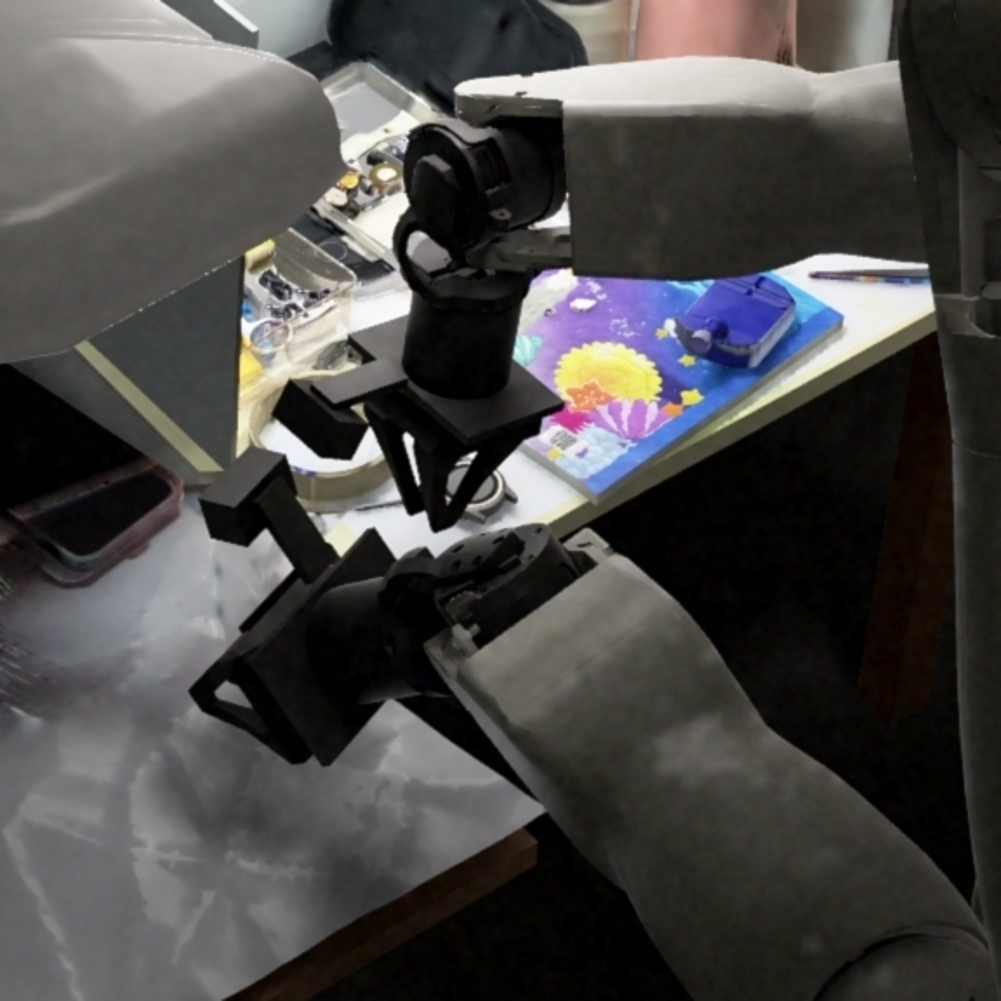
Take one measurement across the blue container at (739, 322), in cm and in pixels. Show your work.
Actual span ≈ 5.2 cm
Edge pixels: (704, 292), (771, 349)
Span in the image = √((771 − 704)² + (349 − 292)²) = 88 px
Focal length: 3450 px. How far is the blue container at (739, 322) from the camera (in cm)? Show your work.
Depth = focal length × actual span / span in the image = 3450 × 5.2 / 88 = 203.9 cm
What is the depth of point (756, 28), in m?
2.071
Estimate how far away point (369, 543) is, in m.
1.654
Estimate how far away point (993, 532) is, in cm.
109.2
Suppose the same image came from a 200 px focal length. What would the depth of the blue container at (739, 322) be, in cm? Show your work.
Depth = focal length × actual span / span in the image = 200 × 5.2 / 88 = 11.8 cm
